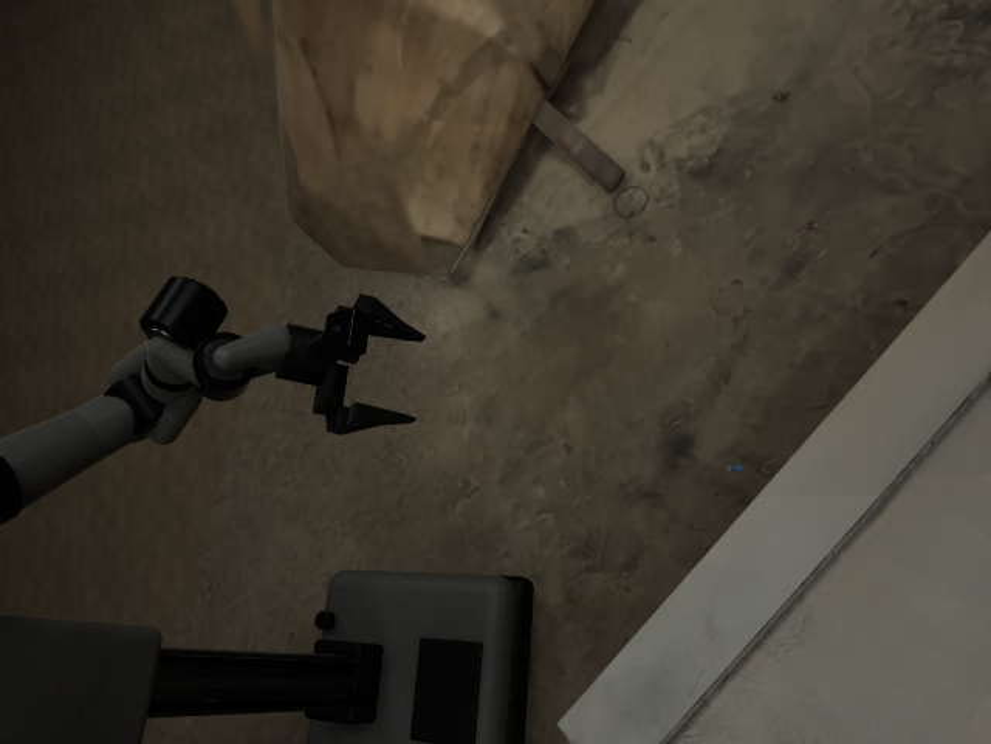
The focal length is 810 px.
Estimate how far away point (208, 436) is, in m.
2.502
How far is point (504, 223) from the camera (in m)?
2.237
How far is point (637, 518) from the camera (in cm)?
179.5
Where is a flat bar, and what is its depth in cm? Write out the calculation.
Position in the image: (610, 169)
Edge pixels: (537, 108), (619, 184)
Apparent span = √((619 − 537)² + (184 − 108)²) = 112 px
Actual span ≈ 30.4 cm
Distance from the camera = focal length × actual span / apparent span = 810 × 30.4 / 112 = 219.9 cm
